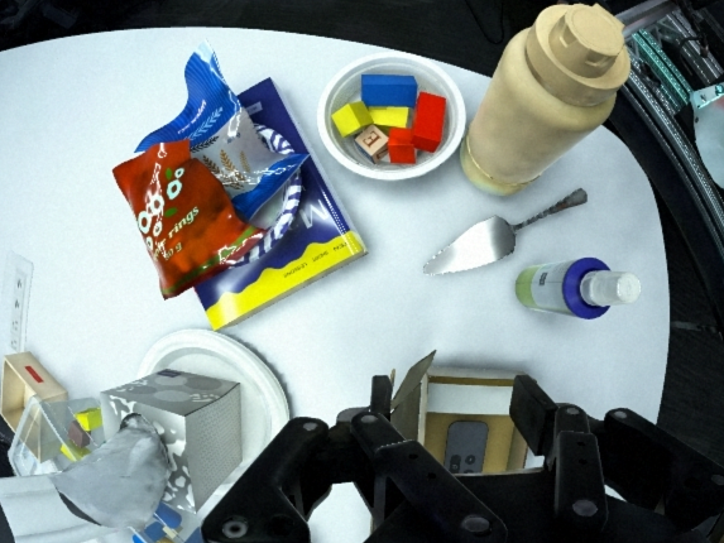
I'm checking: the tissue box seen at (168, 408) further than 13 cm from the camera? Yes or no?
Yes
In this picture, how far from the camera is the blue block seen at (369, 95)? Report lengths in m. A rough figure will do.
0.36 m
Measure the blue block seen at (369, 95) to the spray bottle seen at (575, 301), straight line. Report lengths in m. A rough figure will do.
0.29 m
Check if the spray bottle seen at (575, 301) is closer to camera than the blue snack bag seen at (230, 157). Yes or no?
Yes
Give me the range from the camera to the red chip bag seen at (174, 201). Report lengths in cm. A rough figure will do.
30 cm
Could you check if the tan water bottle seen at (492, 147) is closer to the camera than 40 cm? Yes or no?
Yes
